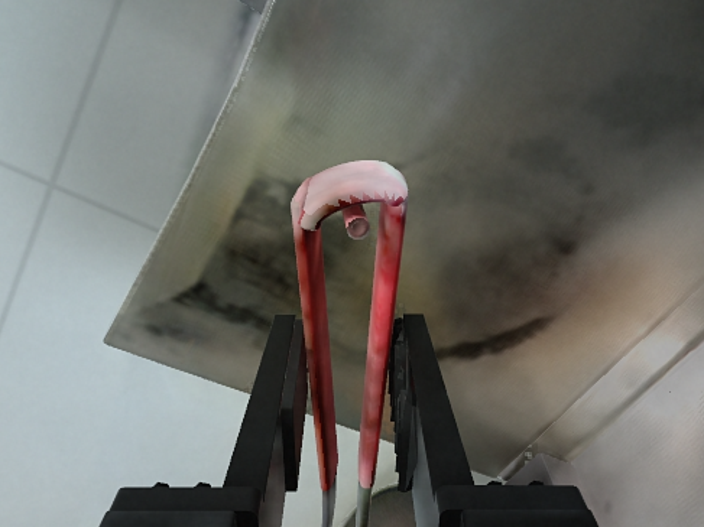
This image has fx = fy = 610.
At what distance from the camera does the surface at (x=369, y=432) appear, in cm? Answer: Depth: 19.4 centimeters.
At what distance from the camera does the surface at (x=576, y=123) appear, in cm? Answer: Depth: 35.4 centimeters.
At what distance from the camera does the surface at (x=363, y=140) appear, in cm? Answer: Depth: 34.7 centimeters.
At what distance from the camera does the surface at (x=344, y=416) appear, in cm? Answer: Depth: 46.9 centimeters.
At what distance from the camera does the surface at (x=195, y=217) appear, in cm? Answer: Depth: 36.4 centimeters.
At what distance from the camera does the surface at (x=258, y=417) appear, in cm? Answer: Depth: 14.0 centimeters.
